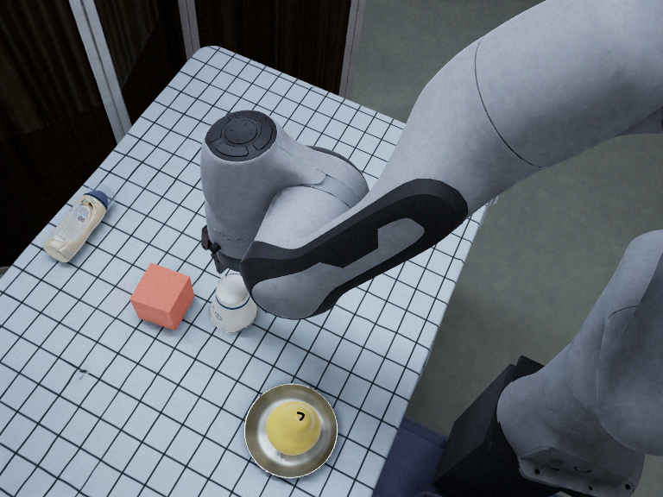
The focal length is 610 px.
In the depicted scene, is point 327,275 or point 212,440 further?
point 212,440

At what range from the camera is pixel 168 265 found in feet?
3.36

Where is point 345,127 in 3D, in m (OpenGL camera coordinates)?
(0.028, 0.241, -1.215)

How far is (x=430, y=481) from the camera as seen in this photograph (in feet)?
4.01

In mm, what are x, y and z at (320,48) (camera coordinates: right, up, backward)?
(-34, 627, -1919)

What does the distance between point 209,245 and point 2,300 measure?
38.3 centimetres

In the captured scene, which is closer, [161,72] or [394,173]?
[394,173]

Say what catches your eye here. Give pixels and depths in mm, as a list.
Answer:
- beige bottle (91, 210): 1015 mm
- yellow pear (301, 430): 825 mm
- orange-red cube (175, 292): 923 mm

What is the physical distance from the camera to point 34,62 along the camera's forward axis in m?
1.15

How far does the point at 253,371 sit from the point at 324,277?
44.4cm

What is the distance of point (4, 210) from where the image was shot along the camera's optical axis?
4.900 ft

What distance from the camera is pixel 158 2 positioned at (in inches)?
57.19

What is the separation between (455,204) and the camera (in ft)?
1.51

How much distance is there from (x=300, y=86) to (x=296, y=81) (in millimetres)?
17

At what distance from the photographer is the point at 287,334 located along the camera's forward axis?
97.8 centimetres

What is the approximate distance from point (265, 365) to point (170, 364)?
14.5cm

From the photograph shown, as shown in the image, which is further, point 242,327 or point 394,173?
point 242,327

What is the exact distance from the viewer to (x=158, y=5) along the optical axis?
1458mm
